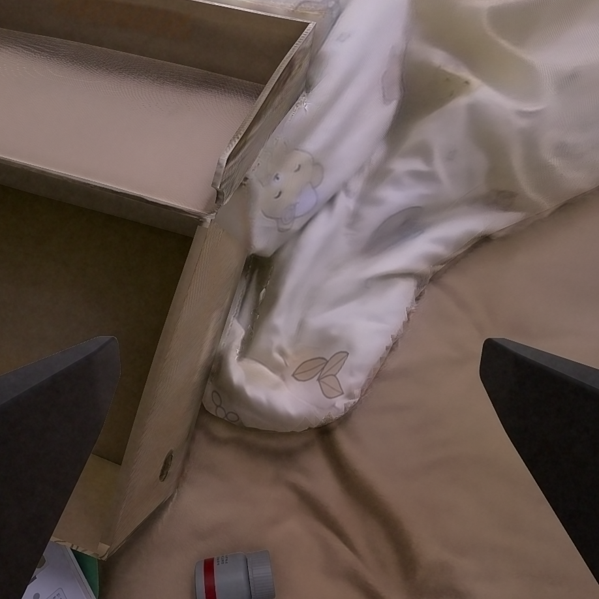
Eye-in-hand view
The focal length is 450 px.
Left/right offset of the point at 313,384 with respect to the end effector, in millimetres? 26 right
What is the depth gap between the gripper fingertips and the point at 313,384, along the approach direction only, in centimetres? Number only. 19.6
